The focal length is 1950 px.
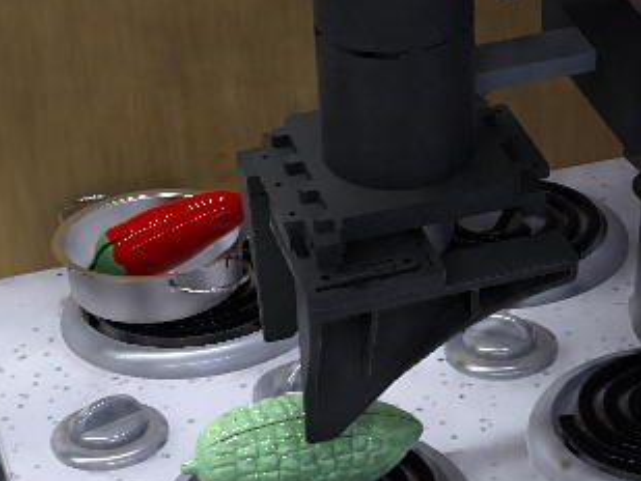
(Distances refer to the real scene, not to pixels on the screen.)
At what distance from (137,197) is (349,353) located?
0.281 meters

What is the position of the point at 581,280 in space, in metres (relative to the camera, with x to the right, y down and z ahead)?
(0.126, 0.020, 0.947)

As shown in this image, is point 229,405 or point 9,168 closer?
point 229,405

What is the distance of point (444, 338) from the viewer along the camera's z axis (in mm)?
712

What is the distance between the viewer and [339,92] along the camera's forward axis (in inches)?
26.86

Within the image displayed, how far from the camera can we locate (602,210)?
100.3 centimetres

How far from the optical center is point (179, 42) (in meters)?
0.985

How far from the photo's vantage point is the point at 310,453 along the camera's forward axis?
2.470ft

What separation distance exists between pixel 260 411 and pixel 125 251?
0.604ft

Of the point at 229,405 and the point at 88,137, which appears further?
the point at 88,137

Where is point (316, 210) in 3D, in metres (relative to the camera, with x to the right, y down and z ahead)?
(-0.001, -0.011, 0.699)

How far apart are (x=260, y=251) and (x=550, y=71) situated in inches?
5.52

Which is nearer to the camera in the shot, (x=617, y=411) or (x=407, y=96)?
(x=407, y=96)

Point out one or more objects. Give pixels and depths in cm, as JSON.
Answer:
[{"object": "green bitter melon", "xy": [266, 453], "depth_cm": 75.0}, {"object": "dial", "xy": [115, 423], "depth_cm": 85.2}]

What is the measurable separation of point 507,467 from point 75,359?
0.227 m

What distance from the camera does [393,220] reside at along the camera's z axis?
69.0cm

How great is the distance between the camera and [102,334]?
3.031 ft

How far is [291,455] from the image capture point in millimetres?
751
